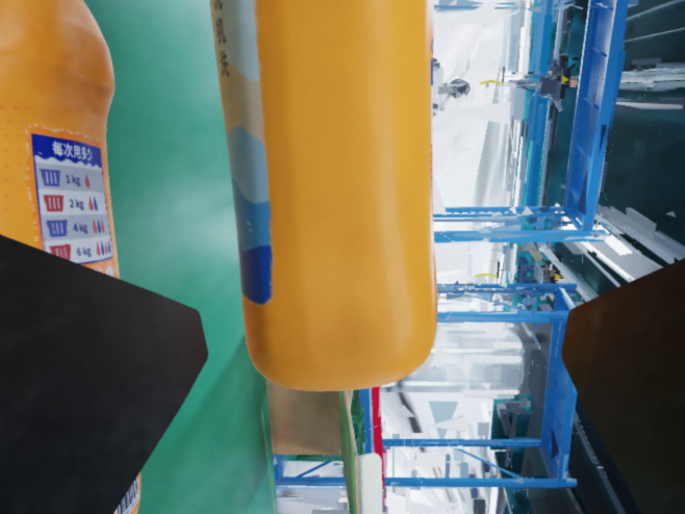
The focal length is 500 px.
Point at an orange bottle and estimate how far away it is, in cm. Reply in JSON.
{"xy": [339, 25], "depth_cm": 12.0}
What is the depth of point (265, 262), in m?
0.145
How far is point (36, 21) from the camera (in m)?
0.172
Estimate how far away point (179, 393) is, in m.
0.090
